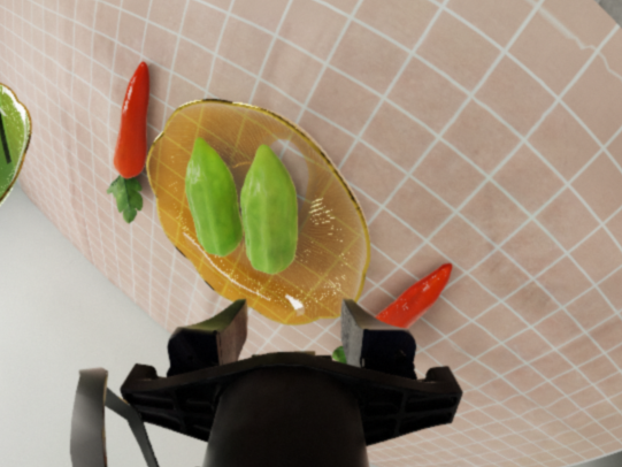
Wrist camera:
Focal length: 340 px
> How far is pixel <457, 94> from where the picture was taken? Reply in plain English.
Maybe 20.1 cm.
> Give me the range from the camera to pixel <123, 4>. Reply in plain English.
It's roughly 25.6 cm from the lens.
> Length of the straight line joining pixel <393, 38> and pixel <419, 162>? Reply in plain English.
Straight line: 9.3 cm.
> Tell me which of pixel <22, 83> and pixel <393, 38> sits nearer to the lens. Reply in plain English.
Pixel <393, 38> is the nearer one.
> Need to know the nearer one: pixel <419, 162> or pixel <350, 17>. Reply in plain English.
Pixel <350, 17> is closer.
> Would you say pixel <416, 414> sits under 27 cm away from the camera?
yep
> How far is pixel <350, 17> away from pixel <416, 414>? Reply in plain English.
That's roughly 23.3 cm.
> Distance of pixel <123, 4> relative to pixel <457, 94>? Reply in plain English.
My estimate is 32.7 cm.
